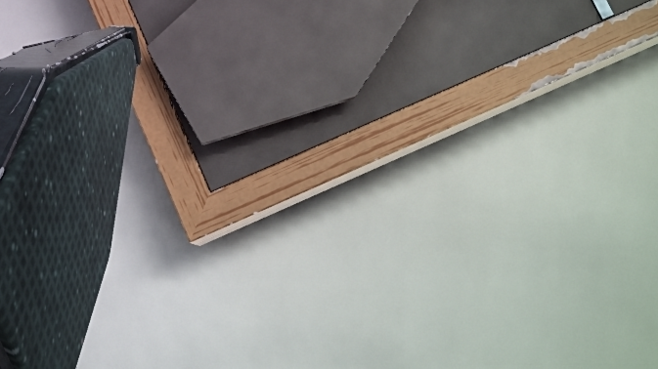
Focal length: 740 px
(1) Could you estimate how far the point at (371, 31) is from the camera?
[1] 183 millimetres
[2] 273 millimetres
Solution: 1
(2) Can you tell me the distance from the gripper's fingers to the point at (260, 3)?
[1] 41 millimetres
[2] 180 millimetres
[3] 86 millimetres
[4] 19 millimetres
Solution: 3
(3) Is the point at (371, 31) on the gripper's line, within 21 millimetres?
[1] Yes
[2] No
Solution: 2
